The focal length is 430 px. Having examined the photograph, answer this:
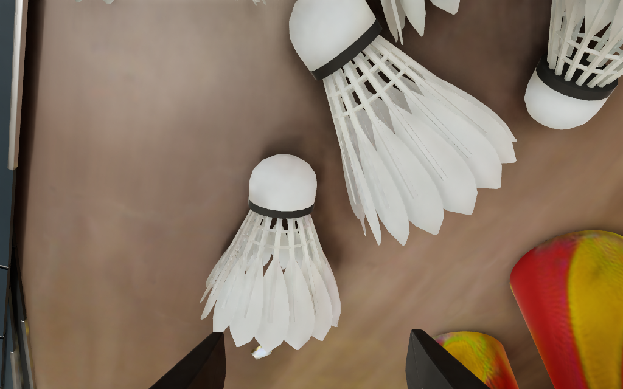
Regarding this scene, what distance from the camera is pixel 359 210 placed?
0.16 metres

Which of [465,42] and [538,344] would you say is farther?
[538,344]

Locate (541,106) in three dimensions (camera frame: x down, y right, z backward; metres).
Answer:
(-0.030, 0.079, -0.145)

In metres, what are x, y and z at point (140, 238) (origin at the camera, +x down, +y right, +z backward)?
(0.022, -0.087, -0.217)

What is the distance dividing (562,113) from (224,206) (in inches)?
5.64

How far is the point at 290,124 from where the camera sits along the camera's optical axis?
0.17 m

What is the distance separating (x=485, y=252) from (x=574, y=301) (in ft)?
0.15

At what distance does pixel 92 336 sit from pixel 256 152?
183mm

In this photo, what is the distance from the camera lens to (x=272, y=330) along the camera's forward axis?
0.589ft

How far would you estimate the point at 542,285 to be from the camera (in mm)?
204

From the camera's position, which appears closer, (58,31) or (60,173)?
(58,31)

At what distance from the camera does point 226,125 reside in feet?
0.57

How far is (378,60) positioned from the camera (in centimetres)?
13.0

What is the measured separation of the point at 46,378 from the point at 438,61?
0.34m

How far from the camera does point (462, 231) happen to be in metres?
0.21

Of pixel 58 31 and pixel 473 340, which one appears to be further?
pixel 473 340

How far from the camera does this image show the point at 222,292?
18.8 centimetres
